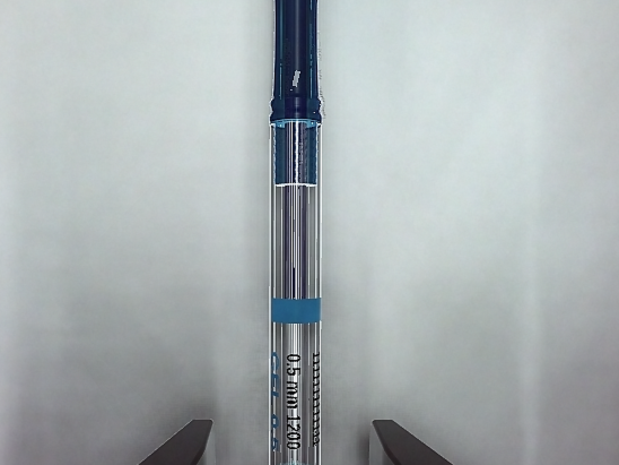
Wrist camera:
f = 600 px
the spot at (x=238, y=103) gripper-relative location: Left: 1.1 centimeters, up: 6.4 centimeters, forward: 2.2 centimeters.
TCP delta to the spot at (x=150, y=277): Left: 2.9 centimeters, up: 3.0 centimeters, forward: 1.4 centimeters.
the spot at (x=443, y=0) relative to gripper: Right: 3.1 centimeters, up: 8.4 centimeters, forward: 2.8 centimeters.
